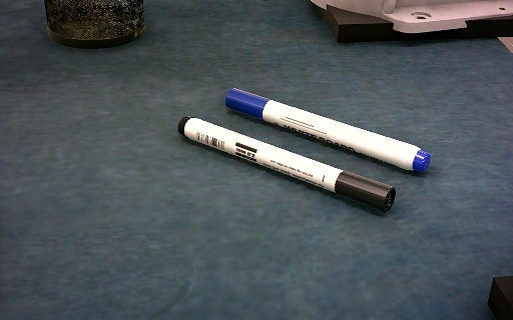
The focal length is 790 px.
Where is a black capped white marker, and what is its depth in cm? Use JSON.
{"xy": [266, 156], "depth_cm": 47.8}
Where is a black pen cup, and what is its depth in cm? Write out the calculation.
Location: (78, 32)
Edges: (47, 24), (145, 24)
Size in the image = 145 - 47 = 98 px
Actual size ≈ 8.1 cm
Distance = focal length × actual size / size in the image = 790 × 8.1 / 98 = 65.3 cm
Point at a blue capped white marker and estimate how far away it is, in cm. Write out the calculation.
Location: (296, 121)
Edges: (343, 146), (350, 126)
Size in the image = √((350 - 343)² + (146 - 126)²) = 21 px
Actual size ≈ 1.4 cm
Distance = focal length × actual size / size in the image = 790 × 1.4 / 21 = 52.7 cm
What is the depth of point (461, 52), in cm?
65.2
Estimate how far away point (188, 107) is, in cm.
55.7
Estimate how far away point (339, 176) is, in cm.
45.4
